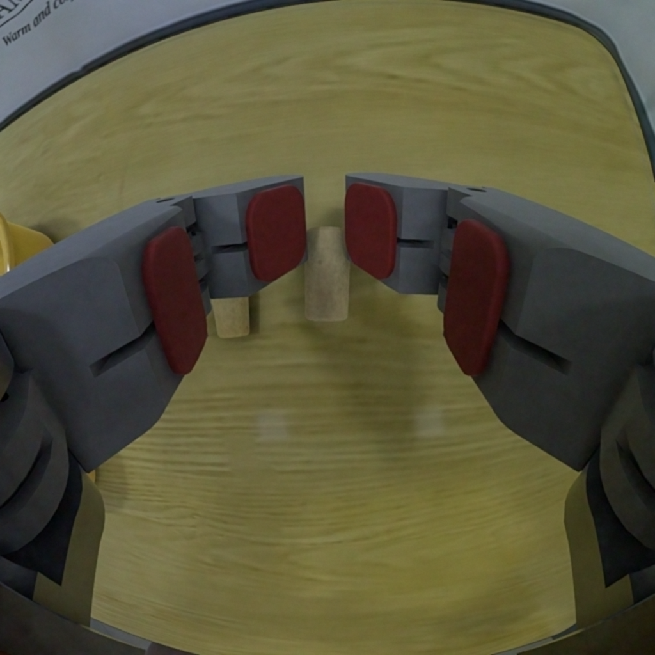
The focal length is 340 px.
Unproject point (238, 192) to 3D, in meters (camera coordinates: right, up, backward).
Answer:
(-0.026, 0.040, -0.092)

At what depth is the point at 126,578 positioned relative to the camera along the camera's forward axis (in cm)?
23.0

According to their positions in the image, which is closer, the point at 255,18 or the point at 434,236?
the point at 434,236

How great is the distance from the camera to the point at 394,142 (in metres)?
0.174

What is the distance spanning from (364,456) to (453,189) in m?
0.162

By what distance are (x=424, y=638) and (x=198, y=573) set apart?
21.3 cm

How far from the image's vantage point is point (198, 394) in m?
0.199

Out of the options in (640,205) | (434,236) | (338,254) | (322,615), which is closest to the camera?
(434,236)

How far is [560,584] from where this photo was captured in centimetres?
19.4

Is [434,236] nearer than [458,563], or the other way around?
[434,236]

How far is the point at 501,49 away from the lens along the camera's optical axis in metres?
0.158

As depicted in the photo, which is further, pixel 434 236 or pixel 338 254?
pixel 338 254

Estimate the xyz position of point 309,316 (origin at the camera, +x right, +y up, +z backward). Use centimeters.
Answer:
(-0.7, 0.5, -14.1)

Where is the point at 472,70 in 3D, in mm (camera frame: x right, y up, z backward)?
(95, 169, -163)

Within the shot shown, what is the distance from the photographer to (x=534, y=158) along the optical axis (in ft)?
0.547

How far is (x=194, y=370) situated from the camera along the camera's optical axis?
0.648ft

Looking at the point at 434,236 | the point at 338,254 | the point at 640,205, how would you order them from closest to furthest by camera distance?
the point at 434,236 → the point at 338,254 → the point at 640,205

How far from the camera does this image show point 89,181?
0.628 feet

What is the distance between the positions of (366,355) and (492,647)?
1.141 ft

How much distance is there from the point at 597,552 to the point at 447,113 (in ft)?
0.711

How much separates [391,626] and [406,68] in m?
0.426

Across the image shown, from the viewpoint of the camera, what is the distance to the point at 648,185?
15.7 cm

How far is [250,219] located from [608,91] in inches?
11.43
